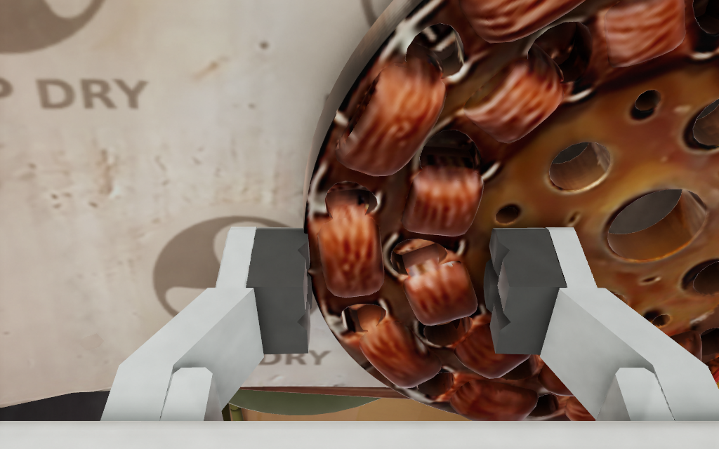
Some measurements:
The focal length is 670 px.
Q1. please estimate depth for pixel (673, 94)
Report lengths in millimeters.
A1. 107 mm

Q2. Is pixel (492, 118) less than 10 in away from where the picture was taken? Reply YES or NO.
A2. YES

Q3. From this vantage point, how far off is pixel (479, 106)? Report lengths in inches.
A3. 4.1 in

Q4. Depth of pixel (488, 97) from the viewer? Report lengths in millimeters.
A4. 102 mm

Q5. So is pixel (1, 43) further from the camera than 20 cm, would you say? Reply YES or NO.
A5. NO

